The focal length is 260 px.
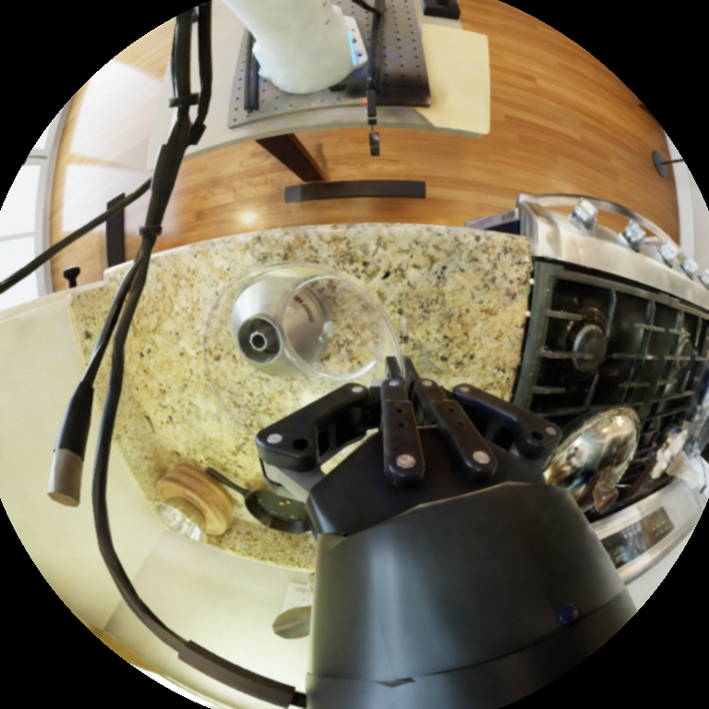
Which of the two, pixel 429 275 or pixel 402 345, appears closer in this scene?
pixel 429 275

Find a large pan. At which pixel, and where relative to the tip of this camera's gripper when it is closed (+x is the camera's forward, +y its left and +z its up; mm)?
(594, 413), offset (103, -336, -80)

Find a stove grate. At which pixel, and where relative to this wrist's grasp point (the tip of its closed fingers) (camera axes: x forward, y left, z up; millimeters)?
(534, 360), offset (145, -230, 1)

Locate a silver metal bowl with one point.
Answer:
[178,520]

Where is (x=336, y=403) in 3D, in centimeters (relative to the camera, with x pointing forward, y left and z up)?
(10.8, 0.7, -2.1)

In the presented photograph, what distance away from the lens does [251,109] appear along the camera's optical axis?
0.273 metres

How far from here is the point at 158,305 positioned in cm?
36.3

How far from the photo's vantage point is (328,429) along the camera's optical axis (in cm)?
10.5

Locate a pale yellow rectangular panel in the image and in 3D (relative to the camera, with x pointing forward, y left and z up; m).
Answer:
(467, 78), at (0.234, -0.189, 0.463)

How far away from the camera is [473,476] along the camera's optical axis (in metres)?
0.070

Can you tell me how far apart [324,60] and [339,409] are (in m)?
0.448

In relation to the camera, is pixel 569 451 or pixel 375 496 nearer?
pixel 375 496

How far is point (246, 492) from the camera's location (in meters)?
0.452

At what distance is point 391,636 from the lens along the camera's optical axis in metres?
0.021

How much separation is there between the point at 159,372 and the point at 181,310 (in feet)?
0.493

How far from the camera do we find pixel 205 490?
44.2cm

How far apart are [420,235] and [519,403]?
283 millimetres

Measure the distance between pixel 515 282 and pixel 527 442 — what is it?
295 mm

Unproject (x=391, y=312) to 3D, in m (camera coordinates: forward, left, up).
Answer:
(0.335, -0.048, 0.054)

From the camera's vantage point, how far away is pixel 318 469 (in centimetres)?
8.4

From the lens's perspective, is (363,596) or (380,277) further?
(380,277)
